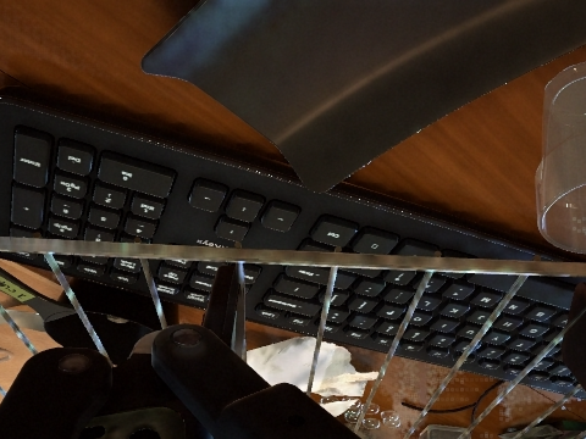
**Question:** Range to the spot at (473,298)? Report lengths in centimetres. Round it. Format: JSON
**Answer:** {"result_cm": 38}

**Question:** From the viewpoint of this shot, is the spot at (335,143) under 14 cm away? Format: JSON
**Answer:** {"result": false}

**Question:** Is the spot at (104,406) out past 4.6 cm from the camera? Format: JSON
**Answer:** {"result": true}

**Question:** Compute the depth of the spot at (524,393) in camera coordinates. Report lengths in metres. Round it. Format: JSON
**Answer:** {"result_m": 0.55}

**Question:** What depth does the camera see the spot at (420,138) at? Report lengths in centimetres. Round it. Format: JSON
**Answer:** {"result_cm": 29}

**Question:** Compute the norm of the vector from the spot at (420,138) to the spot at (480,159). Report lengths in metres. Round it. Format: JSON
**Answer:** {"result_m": 0.03}

